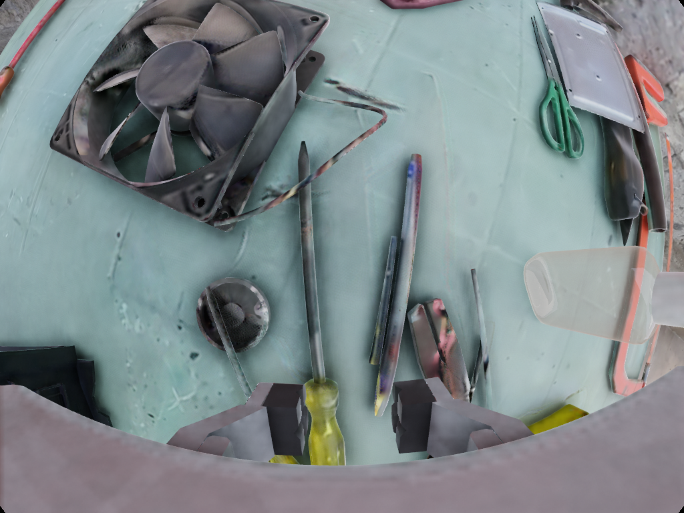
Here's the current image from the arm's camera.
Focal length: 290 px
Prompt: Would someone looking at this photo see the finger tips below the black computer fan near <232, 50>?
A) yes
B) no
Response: A

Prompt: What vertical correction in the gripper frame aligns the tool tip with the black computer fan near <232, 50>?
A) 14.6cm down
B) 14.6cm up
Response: B

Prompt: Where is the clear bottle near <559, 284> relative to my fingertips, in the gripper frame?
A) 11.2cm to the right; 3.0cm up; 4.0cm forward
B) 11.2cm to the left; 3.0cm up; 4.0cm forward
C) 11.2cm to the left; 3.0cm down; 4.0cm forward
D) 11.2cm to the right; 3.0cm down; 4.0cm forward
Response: A

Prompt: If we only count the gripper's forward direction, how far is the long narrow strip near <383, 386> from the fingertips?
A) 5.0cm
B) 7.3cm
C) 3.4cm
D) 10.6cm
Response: A

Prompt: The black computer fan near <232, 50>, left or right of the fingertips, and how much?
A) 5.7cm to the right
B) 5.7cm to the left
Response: B

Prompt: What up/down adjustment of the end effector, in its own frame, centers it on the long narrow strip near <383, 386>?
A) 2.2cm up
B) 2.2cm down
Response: B

